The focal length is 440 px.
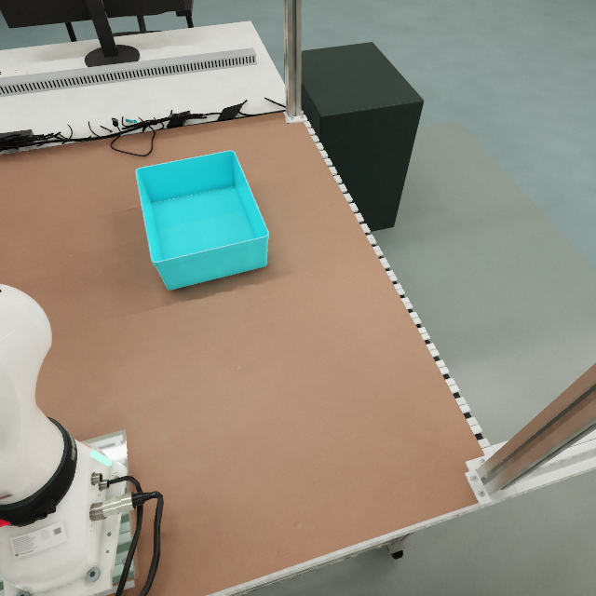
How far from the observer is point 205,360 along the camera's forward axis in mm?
842

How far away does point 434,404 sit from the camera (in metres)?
0.789

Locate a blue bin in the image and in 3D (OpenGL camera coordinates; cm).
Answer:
(200,223), at (-23.9, 18.4, -107.1)

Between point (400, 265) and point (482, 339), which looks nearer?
point (482, 339)

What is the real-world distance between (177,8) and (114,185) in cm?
85.0

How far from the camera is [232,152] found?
1086 mm

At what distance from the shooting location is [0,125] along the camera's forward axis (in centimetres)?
135.9

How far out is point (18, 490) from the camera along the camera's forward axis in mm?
515

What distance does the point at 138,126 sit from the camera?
1.304 meters

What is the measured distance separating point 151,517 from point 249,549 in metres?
0.161

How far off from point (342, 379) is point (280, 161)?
68.8 centimetres

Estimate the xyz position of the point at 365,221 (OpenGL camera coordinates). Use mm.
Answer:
(316, 360, -2044)

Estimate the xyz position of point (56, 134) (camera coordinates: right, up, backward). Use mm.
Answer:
(-727, 492, -1313)

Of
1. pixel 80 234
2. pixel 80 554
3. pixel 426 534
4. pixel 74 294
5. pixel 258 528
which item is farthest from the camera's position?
pixel 426 534

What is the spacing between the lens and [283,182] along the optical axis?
3.849 ft

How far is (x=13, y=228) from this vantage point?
3.488 ft

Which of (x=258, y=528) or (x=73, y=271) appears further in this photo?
(x=73, y=271)

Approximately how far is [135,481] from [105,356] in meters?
0.293
